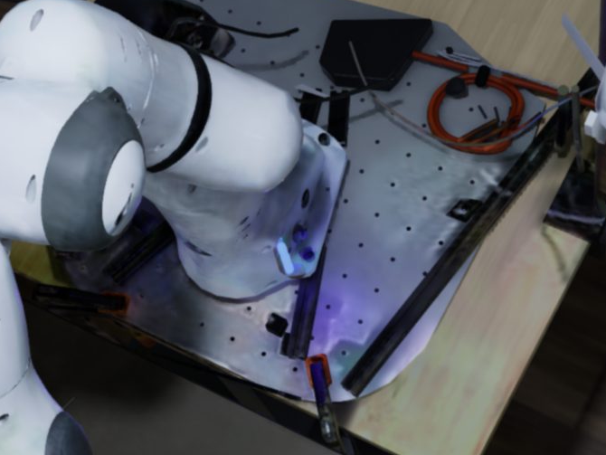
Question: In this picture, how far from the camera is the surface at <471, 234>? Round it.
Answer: About 1.7 m.

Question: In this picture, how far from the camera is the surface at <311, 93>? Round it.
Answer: About 1.8 m.

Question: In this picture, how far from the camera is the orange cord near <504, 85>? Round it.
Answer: About 1.7 m.

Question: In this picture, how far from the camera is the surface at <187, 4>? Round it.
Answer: About 1.7 m.

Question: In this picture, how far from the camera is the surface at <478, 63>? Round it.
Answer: About 1.8 m.

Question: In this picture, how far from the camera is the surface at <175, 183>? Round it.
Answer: About 1.5 m.

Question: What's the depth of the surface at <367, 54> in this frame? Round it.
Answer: About 1.8 m.

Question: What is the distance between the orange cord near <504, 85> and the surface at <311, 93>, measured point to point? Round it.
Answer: About 0.2 m.

